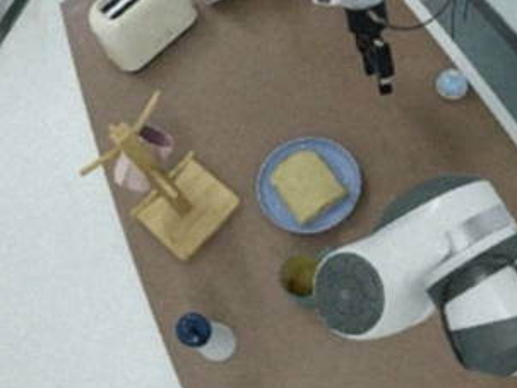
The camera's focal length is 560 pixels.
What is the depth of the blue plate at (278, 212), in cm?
108.2
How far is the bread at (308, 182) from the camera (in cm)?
110.0
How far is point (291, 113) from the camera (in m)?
1.17
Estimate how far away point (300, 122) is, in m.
1.16
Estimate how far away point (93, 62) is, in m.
1.30
